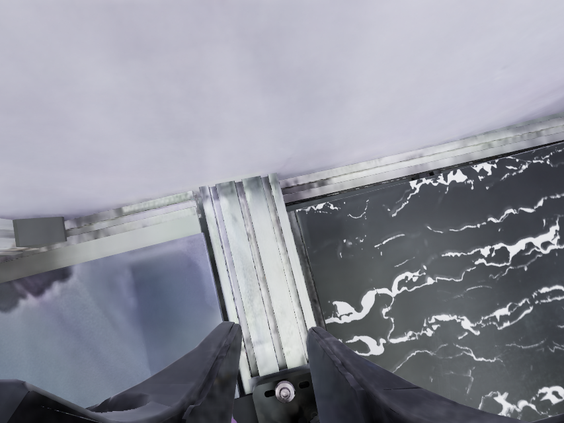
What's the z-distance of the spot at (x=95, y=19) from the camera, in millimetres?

104 millimetres

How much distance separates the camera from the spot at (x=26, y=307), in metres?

0.310 metres

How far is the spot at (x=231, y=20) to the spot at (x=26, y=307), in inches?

14.3 inches

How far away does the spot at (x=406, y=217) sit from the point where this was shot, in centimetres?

34.2 centimetres

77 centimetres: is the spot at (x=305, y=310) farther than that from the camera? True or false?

False

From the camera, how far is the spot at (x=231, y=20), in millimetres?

121 millimetres

